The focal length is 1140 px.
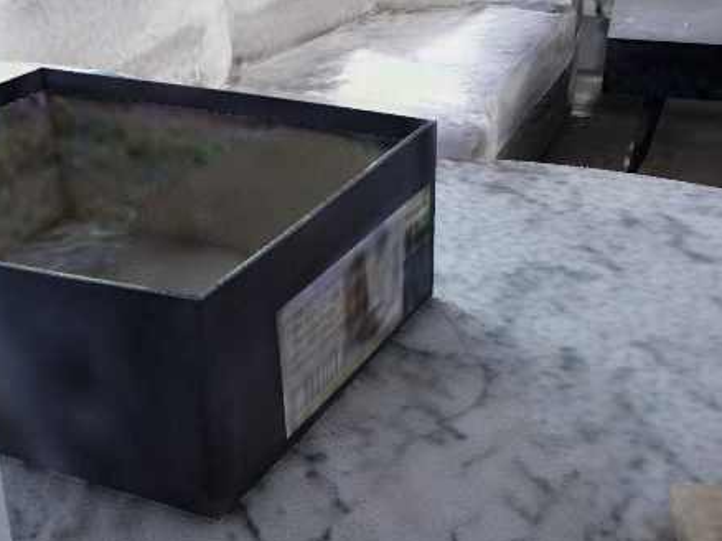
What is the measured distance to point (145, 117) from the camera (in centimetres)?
78.9

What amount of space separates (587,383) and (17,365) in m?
0.309

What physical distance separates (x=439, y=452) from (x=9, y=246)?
37.7 cm

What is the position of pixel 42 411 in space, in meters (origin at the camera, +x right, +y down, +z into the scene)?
(-0.154, 0.068, 0.548)

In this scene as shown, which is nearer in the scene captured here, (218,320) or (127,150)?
(218,320)

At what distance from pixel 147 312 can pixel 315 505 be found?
0.128 metres

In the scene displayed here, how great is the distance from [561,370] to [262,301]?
211 mm

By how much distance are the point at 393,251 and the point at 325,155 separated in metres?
0.108

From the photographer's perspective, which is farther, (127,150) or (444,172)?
(444,172)

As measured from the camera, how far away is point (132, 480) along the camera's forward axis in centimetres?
54.3

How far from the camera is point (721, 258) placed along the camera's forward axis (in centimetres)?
79.2

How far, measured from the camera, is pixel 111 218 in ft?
2.732

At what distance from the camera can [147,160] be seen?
80.1 cm

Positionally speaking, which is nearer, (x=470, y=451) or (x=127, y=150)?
(x=470, y=451)

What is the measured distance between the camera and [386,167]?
63.4 centimetres

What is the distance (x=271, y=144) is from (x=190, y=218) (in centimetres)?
9.1

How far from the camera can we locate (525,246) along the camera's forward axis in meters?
0.810

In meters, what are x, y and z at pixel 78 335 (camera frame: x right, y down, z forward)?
(-0.128, 0.029, 0.514)

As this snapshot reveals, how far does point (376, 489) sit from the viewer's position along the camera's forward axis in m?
0.553

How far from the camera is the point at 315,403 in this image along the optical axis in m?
0.596

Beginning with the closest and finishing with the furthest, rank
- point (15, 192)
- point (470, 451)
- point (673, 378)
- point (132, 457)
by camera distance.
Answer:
point (132, 457) → point (470, 451) → point (673, 378) → point (15, 192)

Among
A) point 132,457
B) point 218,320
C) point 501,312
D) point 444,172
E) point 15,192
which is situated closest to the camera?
point 218,320

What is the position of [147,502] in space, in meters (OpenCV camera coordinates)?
(-0.103, 0.111, 0.544)
